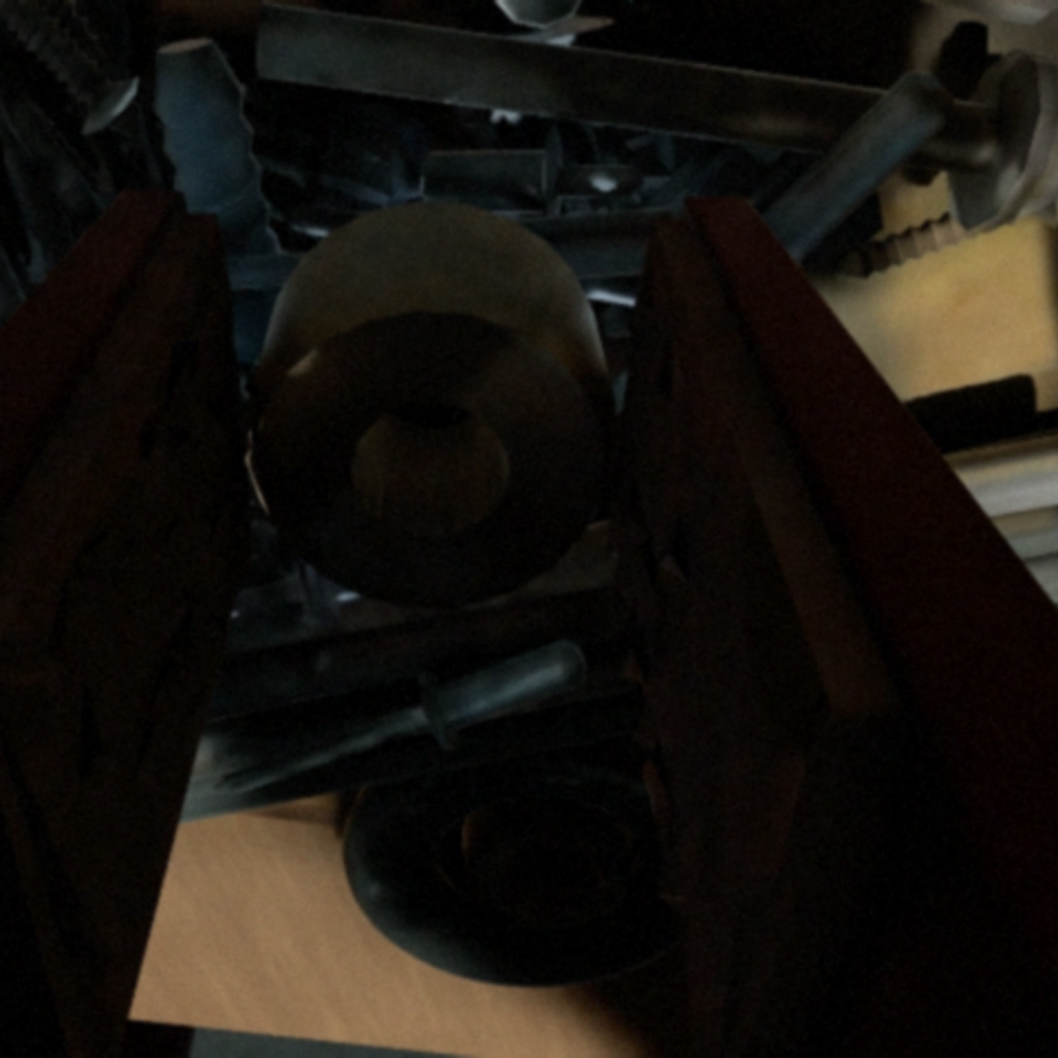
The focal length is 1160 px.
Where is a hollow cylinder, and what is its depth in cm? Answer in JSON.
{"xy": [479, 391], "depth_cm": 6.4}
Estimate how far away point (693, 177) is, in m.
0.102
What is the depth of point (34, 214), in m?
0.101
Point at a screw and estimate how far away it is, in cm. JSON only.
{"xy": [34, 34], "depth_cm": 8.9}
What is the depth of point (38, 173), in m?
0.100
